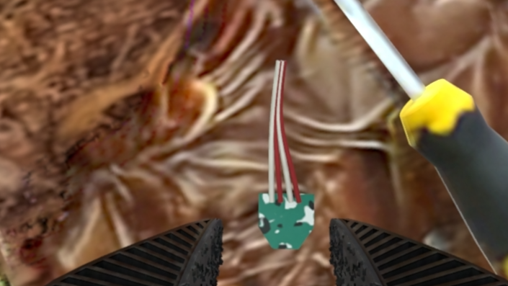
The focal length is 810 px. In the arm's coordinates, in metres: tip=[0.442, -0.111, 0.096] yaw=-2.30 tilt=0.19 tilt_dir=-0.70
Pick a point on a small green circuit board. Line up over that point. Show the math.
Small green circuit board: at (276, 220)
Where the gripper would land: (274, 211)
Offset right in the picture: about 0.001 m
Offset up in the picture: about -0.004 m
Picture right, in the arm's axes = (cos(yaw), sin(yaw)) = (cos(-2.30), sin(-2.30)) = (-0.666, -0.746)
Picture up, in the arm's axes = (-sin(yaw), cos(yaw)) = (0.746, -0.666)
Move = offset right * picture right + offset up * picture up = 0.001 * (-0.666, -0.746) + (-0.004) * (0.746, -0.666) = (-0.004, 0.002) m
Goal = tip + move = (0.442, -0.111) + (-0.004, 0.002) = (0.438, -0.109) m
Distance to move = sqrt((-0.004)^2 + 0.002^2) = 0.004 m
Lined up before moving (within 0.02 m)? 0.004 < 0.02, so yes
